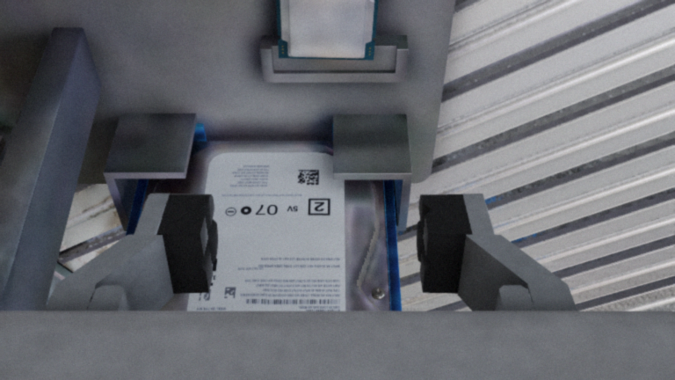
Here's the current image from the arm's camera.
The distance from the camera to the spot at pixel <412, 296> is 17.1 inches.
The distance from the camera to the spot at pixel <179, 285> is 6.4 inches.
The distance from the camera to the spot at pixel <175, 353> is 4.5 inches.
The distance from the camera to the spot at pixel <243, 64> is 11.5 inches.
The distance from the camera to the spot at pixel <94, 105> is 11.3 inches.
